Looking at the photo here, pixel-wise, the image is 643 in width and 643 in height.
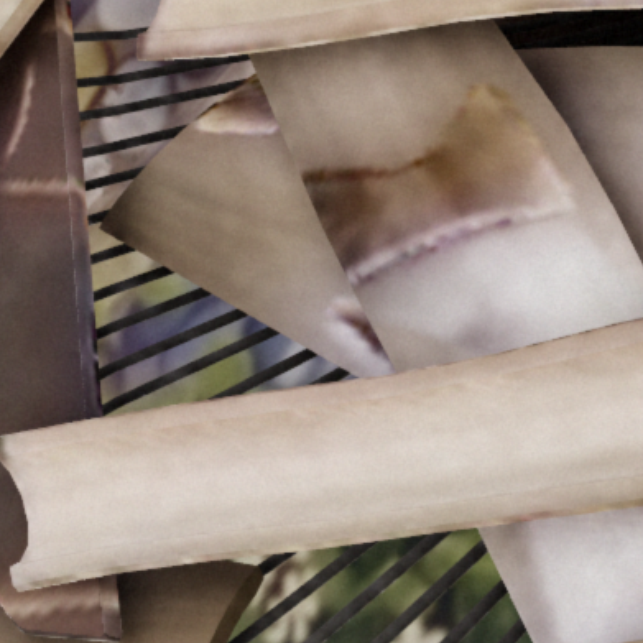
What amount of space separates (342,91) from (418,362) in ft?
0.138

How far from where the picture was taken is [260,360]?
623 mm

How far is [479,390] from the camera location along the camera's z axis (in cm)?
19.5

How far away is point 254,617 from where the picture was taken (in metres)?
0.583

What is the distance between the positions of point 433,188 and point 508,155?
1.0cm

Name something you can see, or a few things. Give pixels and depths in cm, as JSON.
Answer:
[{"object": "long pale strip", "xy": [518, 407], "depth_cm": 19.4}]

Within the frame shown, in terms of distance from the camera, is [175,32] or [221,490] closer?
[221,490]

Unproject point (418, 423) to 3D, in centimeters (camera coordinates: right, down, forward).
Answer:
(1.0, 1.1, 20.2)

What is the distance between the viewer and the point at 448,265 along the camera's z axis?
0.219 meters

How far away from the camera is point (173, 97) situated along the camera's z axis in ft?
0.950

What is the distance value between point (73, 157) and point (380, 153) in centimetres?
4.9

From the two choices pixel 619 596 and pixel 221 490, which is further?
pixel 221 490

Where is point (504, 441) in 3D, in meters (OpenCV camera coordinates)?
(0.019, 0.013, 0.196)

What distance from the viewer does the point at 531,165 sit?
0.715 ft

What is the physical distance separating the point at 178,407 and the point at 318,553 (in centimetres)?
36.5

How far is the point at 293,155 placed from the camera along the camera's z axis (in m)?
0.248

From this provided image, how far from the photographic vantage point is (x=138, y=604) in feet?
0.776

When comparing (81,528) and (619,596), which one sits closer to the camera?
(619,596)
